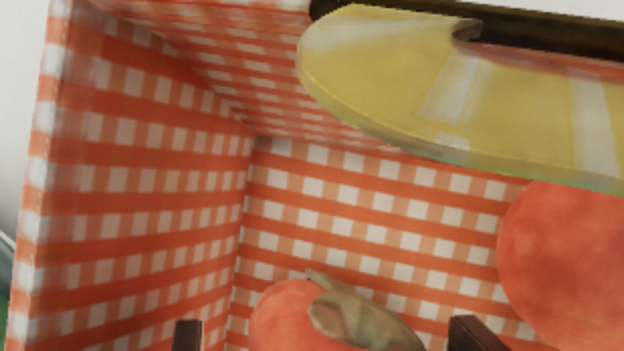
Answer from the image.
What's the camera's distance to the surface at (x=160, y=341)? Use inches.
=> 6.4 in or so.
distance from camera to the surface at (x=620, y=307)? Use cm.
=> That's 14.8 cm.
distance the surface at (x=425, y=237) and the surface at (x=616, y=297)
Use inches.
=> About 2.4 in, straight-line.
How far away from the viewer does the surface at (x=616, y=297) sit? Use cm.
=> It's 14.7 cm away.
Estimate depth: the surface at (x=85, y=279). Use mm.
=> It's 130 mm away.
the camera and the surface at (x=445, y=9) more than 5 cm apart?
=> Yes.
